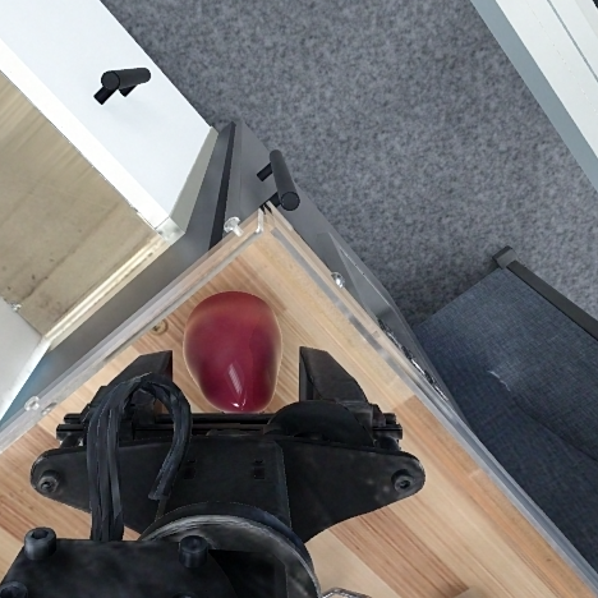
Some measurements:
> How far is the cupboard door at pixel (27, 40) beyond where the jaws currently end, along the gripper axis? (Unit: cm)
16.9 cm
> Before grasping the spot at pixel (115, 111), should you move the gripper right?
no
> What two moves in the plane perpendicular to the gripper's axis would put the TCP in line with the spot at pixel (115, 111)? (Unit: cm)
left by 8.7 cm / up by 10.4 cm
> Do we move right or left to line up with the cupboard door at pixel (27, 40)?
left
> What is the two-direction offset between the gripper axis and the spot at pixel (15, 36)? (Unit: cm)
left by 12.8 cm / up by 14.2 cm
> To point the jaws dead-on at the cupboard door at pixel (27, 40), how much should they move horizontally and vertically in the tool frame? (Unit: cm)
left by 12.6 cm / up by 14.2 cm
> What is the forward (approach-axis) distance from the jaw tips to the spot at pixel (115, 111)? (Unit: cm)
21.9 cm
